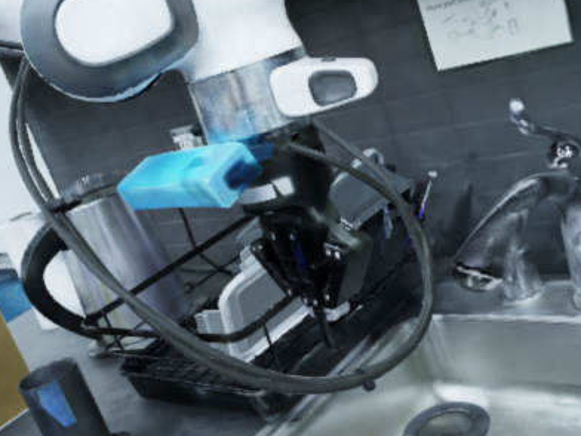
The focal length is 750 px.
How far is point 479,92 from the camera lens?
3.057ft

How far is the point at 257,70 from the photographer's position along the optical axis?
1.625 ft

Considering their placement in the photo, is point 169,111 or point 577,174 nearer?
point 577,174

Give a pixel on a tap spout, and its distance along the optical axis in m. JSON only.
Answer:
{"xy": [501, 245], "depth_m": 0.579}

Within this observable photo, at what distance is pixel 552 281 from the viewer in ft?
2.906

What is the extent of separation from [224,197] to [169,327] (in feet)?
0.284

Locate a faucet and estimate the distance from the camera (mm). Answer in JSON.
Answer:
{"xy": [575, 157], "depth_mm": 750}

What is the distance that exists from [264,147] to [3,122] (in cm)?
162.1

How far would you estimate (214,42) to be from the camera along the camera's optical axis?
494 mm

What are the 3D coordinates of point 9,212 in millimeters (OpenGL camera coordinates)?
(-793, 15, -2139)

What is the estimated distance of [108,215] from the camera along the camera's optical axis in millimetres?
1095

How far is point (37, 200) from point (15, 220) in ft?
3.239

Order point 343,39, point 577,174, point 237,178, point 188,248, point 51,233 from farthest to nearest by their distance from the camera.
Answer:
point 188,248 → point 51,233 → point 343,39 → point 577,174 → point 237,178

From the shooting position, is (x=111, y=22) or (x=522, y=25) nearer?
(x=111, y=22)

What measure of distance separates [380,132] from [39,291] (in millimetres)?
542

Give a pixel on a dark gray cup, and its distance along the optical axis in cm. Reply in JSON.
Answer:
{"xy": [54, 415], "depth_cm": 78.8}

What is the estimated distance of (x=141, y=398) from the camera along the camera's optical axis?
3.234 feet

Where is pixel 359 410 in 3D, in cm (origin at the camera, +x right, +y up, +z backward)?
(8.1, -22.4, -87.3)

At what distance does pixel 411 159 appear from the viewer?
1.038 metres

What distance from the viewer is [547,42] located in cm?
85.1
